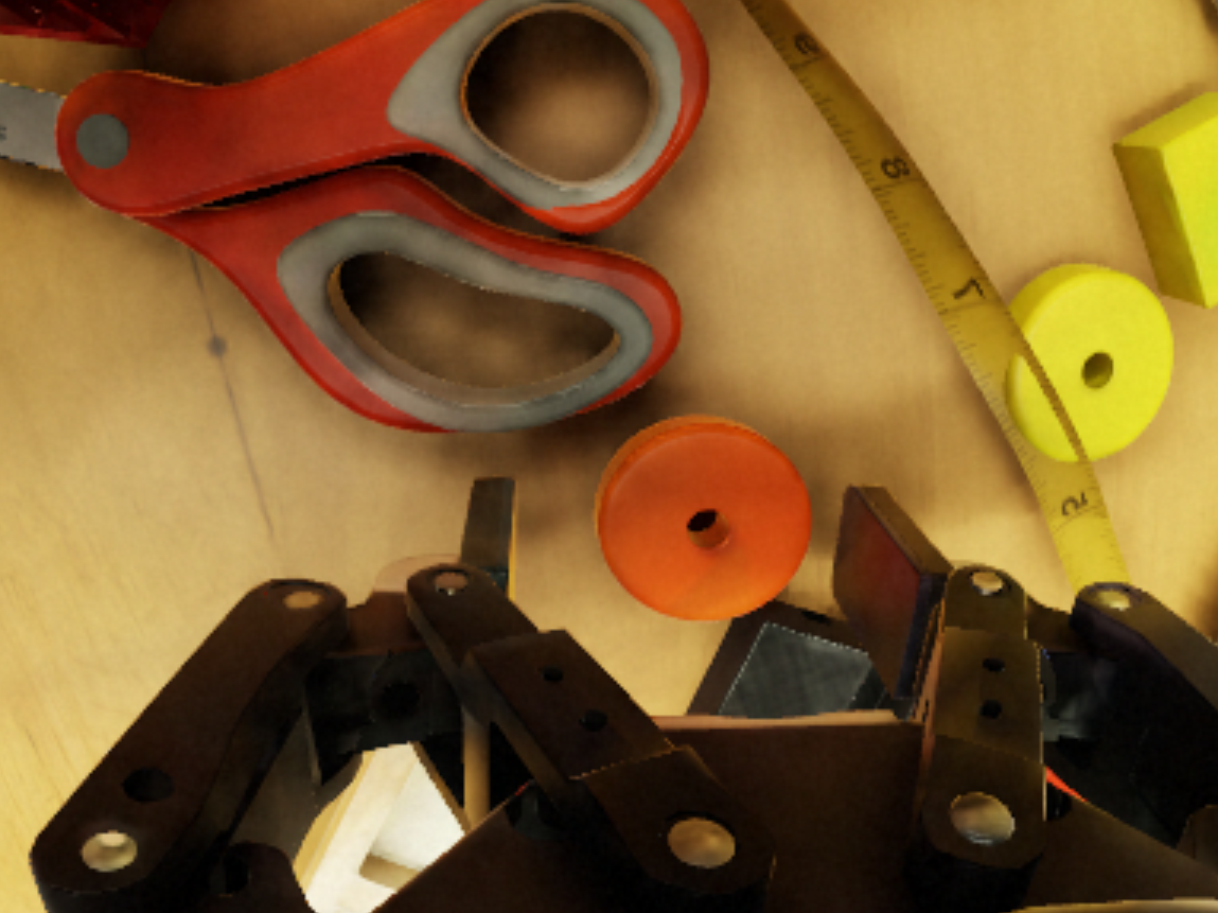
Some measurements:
deeper of the orange disc at (717, 472) and the orange handled scissors ... The orange disc.
required jaw opening for the orange disc at (717, 472) ... 3.8 cm.
